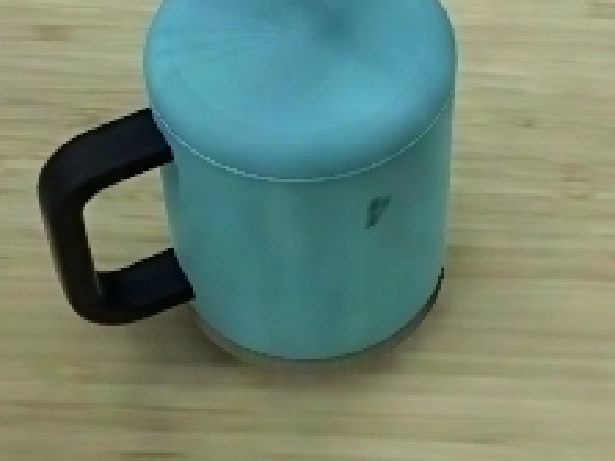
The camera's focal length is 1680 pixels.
**Question:** Given the teal mug located at x=249, y=153 and pixel x=541, y=158, return the one closer to the camera.
**Answer:** The teal mug located at x=249, y=153.

**Question:** Tell me the distance from the camera to pixel x=153, y=84. Give it in inches.
**Answer:** 18.7 inches.

**Question:** How far does the camera sit from pixel x=307, y=385? Give it in inches.
**Answer:** 21.4 inches.

**Question:** i need the depth for pixel x=506, y=357
Give it in inches.
**Answer:** 21.6 inches.

**Question:** From the camera's point of view, is pixel x=260, y=238 or pixel x=522, y=89 farther away?
**Answer:** Pixel x=522, y=89.

**Question:** How far away does pixel x=106, y=437 sit from the point where this was shot? Give it in inches.
**Answer:** 21.1 inches.

